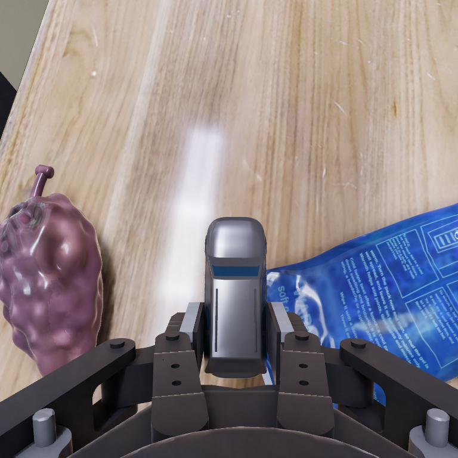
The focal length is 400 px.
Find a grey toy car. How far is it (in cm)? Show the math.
Position in the image: (243, 289)
Edges: (235, 217), (235, 377)
Size in pixels = 377 − 217 = 160 px
Physical size ≈ 7.3 cm
Depth = focal length × physical size / size in pixels = 400 × 7.3 / 160 = 18.2 cm
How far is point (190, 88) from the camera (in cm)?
36.0
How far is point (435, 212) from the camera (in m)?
0.31
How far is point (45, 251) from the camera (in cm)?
25.6
